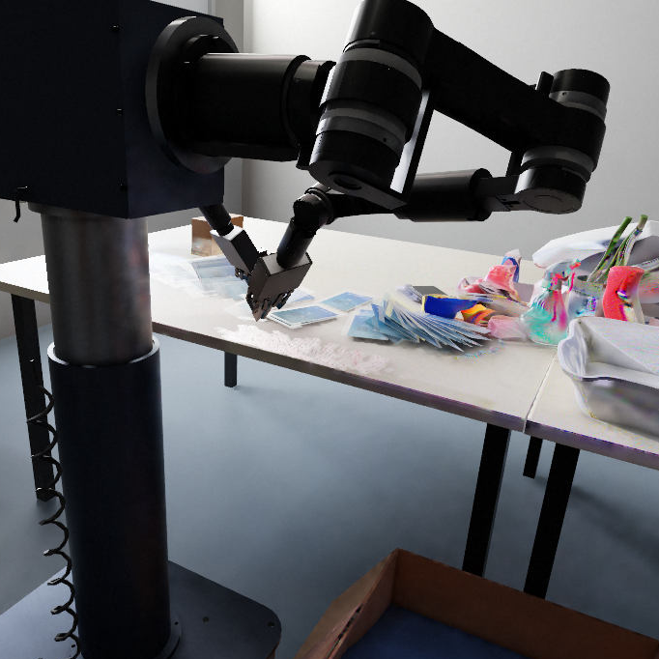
- the white plastic bin @ (643, 363) distance to camera (centimetres): 117
- viewer distance to the spot at pixel (158, 398) (centimetres): 91
- the spot at pixel (158, 398) to the white plastic bin @ (643, 363) straight line (centimetres): 90
- the spot at pixel (211, 473) → the spot at pixel (415, 141) length (centimetres): 166
- estimated depth of the spot at pixel (332, 108) (centimetres): 58
- the spot at pixel (211, 473) distance from lens (centimetres): 205
- camera range to the spot at pixel (415, 141) (centimetres): 61
